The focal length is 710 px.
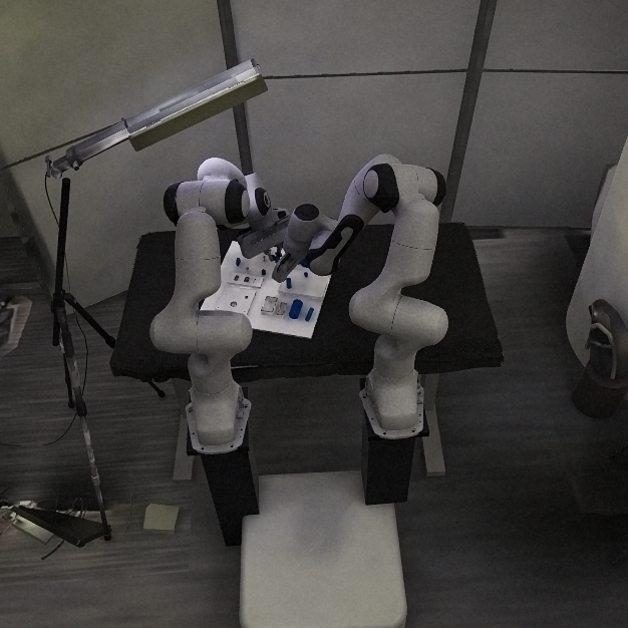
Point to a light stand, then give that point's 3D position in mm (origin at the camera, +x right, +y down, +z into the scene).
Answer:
(218, 95), at (-237, -539, 1757)

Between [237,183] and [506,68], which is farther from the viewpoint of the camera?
[506,68]

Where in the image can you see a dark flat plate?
(45, 520)

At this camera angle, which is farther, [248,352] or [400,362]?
[248,352]

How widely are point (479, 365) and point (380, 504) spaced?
607 millimetres

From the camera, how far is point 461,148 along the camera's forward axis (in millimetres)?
3229

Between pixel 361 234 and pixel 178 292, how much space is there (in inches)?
38.89

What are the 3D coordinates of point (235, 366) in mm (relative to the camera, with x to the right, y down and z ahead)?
(-241, 161, 2173)

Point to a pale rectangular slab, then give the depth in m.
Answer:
(161,518), 2.608 m

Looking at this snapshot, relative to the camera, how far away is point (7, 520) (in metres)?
2.638

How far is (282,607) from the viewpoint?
218.6 centimetres

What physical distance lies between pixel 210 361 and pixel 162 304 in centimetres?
60.7

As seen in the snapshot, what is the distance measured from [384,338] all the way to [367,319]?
127 mm

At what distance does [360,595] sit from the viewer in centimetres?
220.4

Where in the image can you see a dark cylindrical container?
(594, 400)

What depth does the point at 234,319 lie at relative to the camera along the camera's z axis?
1756 millimetres

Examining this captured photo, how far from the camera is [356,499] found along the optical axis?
242.3cm

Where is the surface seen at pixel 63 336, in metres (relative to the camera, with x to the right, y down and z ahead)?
(-0.780, 0.070, 2.219)

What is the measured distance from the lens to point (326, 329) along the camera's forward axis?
225.3 cm

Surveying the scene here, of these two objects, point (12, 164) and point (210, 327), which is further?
point (12, 164)

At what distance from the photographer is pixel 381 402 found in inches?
76.53
